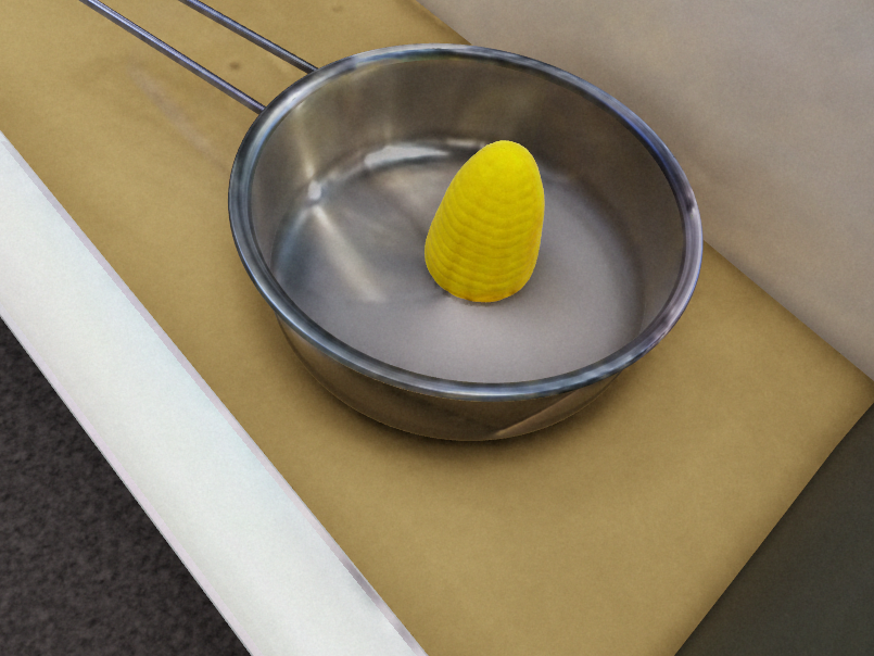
The yellow corn seen at <499, 210> measures 0.027 metres across.
A straight line from the yellow corn seen at <499, 210> to the silver metal pot seen at <612, 204> would be 0.051 metres long.
The z-distance from the camera to the yellow corn seen at <499, 210> is 0.156 metres.
In the real world, the longest dimension of the yellow corn seen at <499, 210> is about 0.043 metres.
